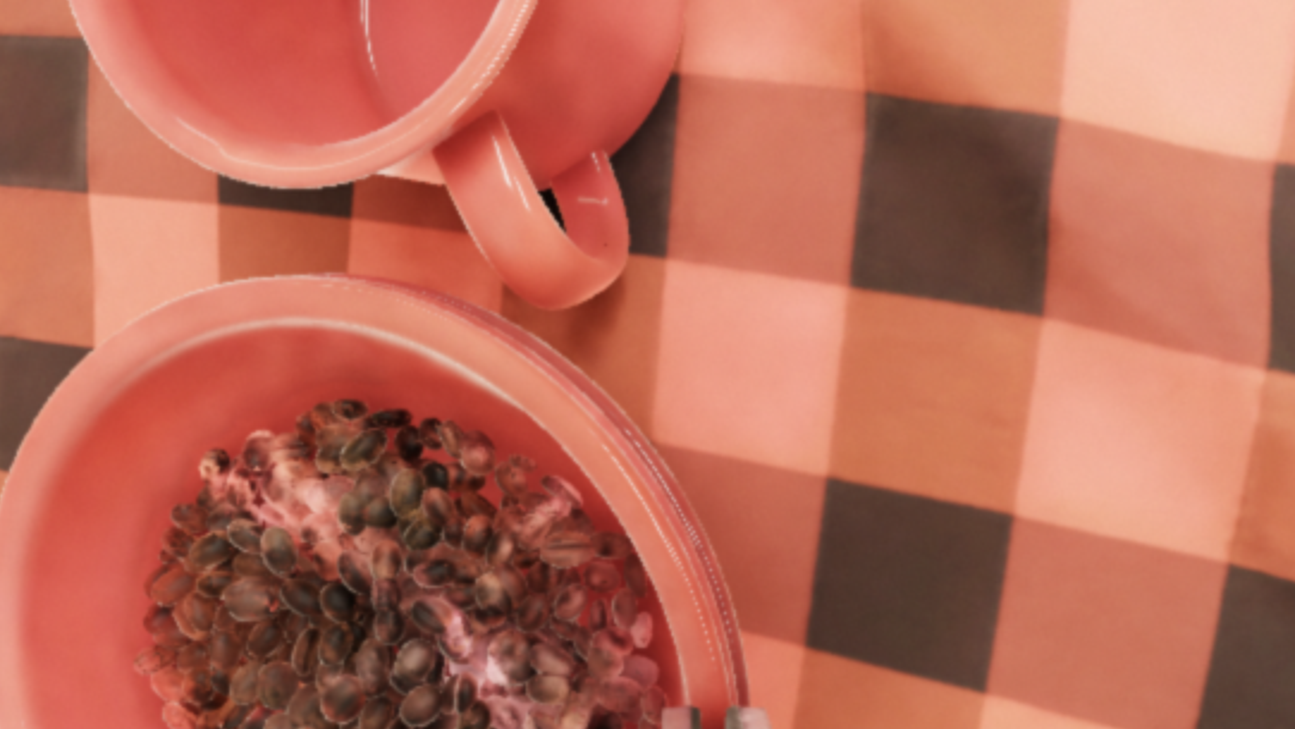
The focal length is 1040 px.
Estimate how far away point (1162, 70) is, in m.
0.196
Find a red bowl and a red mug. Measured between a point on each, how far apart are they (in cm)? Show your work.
Red bowl: at (101, 505), depth ≈ 22.3 cm
Red mug: at (383, 25), depth ≈ 24.0 cm
Offset in the image plane ≈ 12.3 cm
Depth offset = 24.0 - 22.3 = 1.7 cm
Total distance = sqrt(offset in the image plane^2 + depth offset^2) = sqrt(12.3^2 + 1.7^2) = 12.4 cm
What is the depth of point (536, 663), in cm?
21.4
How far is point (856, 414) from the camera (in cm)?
22.3
